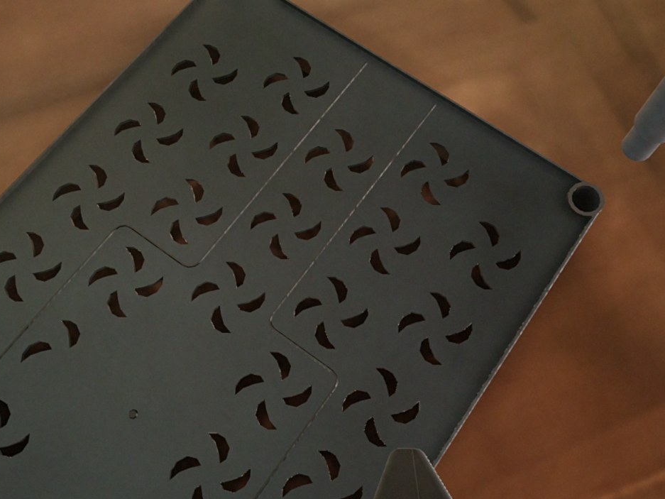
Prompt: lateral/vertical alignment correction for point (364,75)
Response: That's 10 mm to the left and 8 mm up.

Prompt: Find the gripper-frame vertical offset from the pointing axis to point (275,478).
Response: In the gripper's frame, the vertical correction needed to align with point (275,478) is 120 mm down.

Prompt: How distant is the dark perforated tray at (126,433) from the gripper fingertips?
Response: 198 mm in a straight line.

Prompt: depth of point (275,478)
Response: I'd say 265 mm.

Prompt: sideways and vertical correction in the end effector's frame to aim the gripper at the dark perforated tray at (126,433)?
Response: Aligning the claw with the dark perforated tray at (126,433) in the gripper frame takes 104 mm to the left and 107 mm down.

